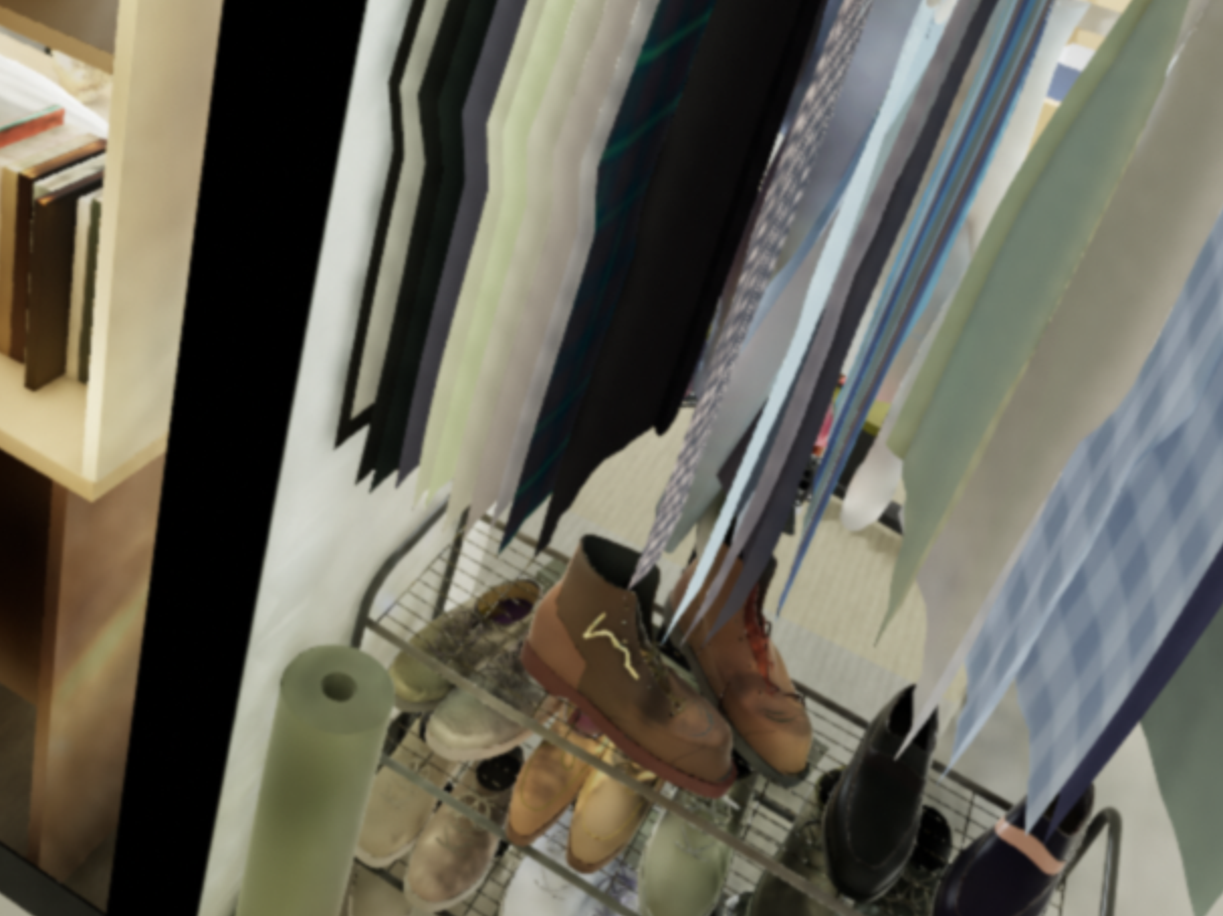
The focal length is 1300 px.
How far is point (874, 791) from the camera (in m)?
1.520
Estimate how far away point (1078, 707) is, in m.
1.107
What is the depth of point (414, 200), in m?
1.168
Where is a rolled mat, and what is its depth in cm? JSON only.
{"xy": [340, 755], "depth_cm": 139.0}
